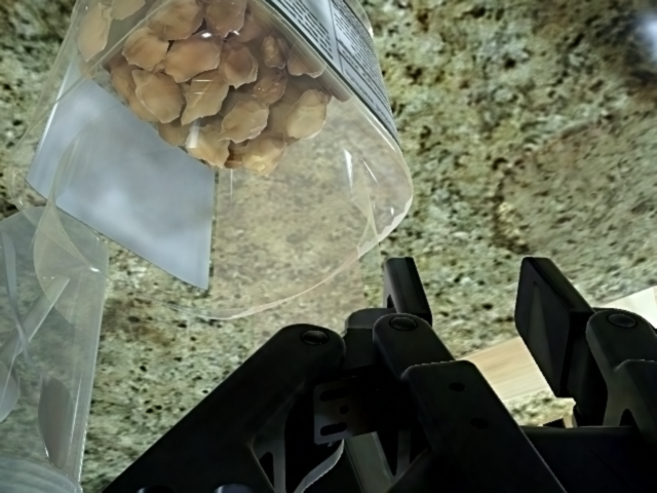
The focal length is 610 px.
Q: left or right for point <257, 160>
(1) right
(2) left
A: (2)
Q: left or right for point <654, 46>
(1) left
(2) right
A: (2)
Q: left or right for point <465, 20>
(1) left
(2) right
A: (2)
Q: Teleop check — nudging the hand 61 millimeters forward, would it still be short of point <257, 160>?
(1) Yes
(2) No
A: (1)
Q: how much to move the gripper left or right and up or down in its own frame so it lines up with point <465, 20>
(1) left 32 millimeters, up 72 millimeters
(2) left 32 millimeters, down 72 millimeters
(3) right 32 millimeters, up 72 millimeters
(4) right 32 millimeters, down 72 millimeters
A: (3)
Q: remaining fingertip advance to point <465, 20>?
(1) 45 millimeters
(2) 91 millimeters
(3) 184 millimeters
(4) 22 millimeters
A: (3)
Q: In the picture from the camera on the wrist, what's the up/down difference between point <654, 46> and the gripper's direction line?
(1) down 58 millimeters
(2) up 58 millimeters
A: (2)
